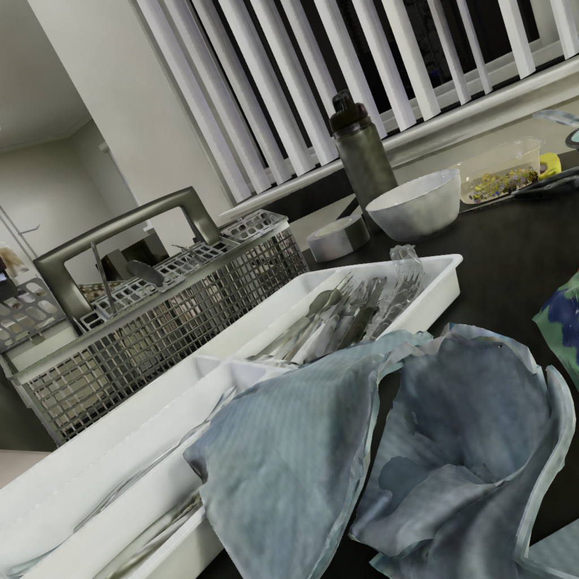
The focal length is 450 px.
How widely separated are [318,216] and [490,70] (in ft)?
1.764

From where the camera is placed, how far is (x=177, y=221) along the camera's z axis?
60.43 inches

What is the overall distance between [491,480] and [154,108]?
1.393 meters

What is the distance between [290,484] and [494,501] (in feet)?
0.405

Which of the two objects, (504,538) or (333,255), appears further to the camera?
(333,255)

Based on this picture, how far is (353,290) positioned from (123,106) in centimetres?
115.5

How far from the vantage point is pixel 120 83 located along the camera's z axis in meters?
1.374

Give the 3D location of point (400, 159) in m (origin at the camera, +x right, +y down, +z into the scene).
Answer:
(0.267, -0.314, 1.073)

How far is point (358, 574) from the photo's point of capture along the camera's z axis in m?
0.249

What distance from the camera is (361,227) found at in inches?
34.30

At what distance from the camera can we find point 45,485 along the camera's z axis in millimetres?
471

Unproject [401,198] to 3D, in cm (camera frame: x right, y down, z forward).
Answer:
(20.8, -17.0, 83.1)

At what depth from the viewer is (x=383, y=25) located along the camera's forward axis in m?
1.087

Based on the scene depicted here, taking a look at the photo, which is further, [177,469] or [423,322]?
[423,322]

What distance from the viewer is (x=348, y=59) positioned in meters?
1.061

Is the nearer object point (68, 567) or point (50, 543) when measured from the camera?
point (68, 567)

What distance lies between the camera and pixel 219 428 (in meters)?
0.337
